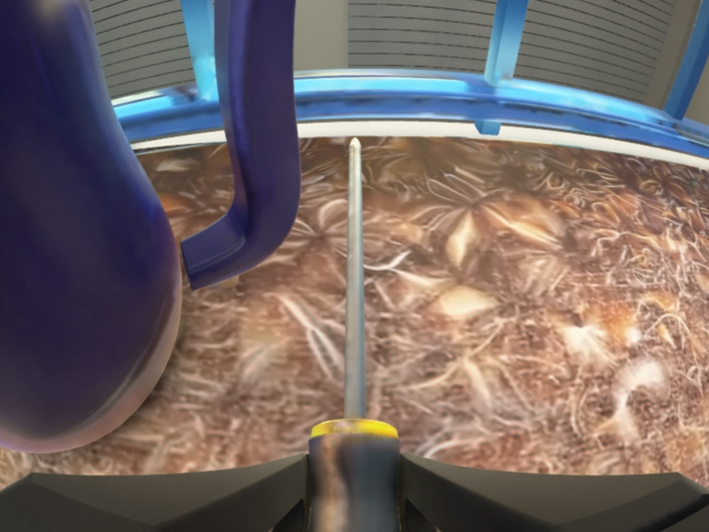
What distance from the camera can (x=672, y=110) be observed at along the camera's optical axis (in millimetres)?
244

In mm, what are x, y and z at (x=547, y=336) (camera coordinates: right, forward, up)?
(89, 150, -32)

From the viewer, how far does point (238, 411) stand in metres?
0.129

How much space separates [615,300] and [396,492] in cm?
16.0

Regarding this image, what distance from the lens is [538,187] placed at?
8.75 inches

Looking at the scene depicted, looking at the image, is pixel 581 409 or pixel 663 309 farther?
pixel 663 309

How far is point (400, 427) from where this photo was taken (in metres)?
0.127

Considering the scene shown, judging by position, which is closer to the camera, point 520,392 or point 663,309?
point 520,392

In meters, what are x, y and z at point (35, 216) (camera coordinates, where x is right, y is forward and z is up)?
(-0.076, 0.064, 0.012)

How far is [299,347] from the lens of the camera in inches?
5.84

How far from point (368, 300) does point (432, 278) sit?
0.033 m

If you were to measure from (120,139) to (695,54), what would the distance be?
0.435 metres

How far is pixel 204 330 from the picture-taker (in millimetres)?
152

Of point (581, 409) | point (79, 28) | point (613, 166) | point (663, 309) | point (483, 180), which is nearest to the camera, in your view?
point (79, 28)

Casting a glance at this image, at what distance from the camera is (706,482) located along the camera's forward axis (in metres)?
0.092

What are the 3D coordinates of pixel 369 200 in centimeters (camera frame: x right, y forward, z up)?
(0.9, 20.9, 3.8)

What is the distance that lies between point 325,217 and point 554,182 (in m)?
0.162

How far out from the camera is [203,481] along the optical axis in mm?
40

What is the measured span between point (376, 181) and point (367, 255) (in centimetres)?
6.1

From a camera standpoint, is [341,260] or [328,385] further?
[341,260]

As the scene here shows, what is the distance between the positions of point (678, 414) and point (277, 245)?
0.661 ft

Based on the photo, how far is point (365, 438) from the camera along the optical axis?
80mm

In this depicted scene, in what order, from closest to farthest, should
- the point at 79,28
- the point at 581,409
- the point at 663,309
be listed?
the point at 79,28
the point at 581,409
the point at 663,309
